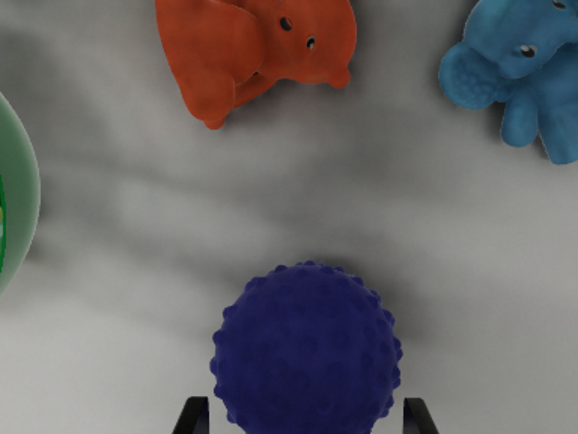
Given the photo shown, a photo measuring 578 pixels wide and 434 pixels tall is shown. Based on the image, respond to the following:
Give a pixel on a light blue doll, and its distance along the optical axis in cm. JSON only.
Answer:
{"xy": [539, 65], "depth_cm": 20.7}

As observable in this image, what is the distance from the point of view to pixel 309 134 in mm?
241

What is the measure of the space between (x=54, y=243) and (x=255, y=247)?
0.343 feet

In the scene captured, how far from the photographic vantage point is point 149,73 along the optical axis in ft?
0.769

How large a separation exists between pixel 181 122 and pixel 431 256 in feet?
0.484

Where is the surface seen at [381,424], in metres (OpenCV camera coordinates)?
(0.054, 0.120, 0.275)

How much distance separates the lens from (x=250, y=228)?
0.251 meters

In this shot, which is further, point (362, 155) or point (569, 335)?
point (569, 335)

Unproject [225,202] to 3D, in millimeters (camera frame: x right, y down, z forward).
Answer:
(-33, -7, 248)

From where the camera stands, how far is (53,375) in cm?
26.8

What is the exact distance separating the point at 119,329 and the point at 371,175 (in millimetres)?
159

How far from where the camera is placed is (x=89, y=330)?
0.263m

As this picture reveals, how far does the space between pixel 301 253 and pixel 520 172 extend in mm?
121

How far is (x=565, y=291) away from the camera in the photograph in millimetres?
258

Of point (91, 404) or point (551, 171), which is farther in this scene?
point (91, 404)

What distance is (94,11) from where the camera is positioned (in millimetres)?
229

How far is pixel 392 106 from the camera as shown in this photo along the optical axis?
0.238 meters

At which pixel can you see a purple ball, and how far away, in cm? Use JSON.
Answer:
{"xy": [306, 374], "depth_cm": 17.8}

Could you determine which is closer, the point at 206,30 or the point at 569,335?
the point at 206,30
